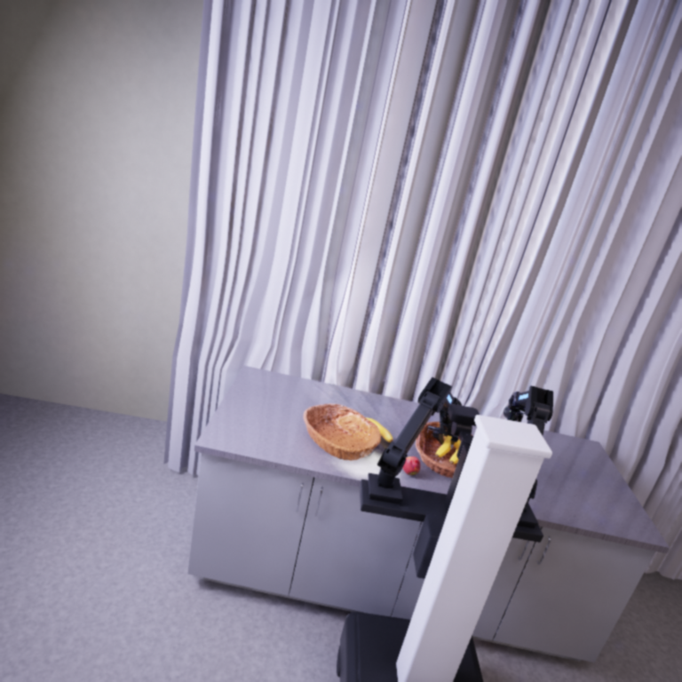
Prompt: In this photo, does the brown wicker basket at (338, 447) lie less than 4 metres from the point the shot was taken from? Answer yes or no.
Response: yes

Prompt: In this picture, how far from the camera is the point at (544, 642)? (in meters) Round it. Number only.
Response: 2.4

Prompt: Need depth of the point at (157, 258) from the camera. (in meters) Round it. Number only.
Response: 3.2

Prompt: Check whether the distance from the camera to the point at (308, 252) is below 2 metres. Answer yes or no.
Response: no

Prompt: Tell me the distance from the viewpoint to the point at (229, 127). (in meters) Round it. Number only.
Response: 2.4

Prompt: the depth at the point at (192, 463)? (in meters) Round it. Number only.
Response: 3.1

